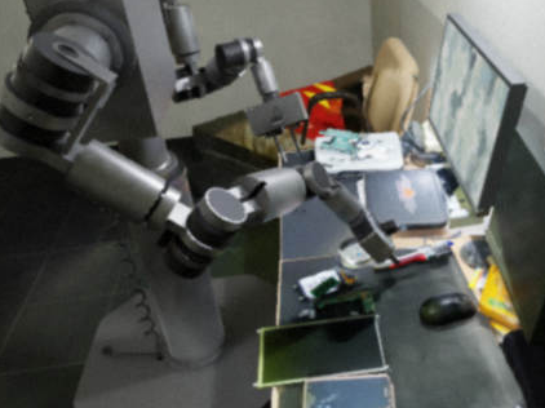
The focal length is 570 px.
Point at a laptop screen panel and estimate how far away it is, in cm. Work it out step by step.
Pixel: (302, 360)
Opposite edges: (258, 356), (379, 340)
Size in pixels = √((379 − 258)² + (356 − 340)²) = 122 px
Actual size ≈ 23.9 cm
Distance from the camera = focal length × actual size ÷ size in pixels = 570 × 23.9 ÷ 122 = 111.7 cm
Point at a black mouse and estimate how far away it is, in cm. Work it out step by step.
Pixel: (451, 309)
Opposite edges: (418, 315), (473, 301)
Size in pixels = √((473 − 418)² + (315 − 301)²) = 57 px
Actual size ≈ 11.7 cm
Distance from the camera = focal length × actual size ÷ size in pixels = 570 × 11.7 ÷ 57 = 117.0 cm
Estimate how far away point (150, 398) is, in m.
1.502
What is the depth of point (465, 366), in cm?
106.5
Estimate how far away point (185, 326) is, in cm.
151.0
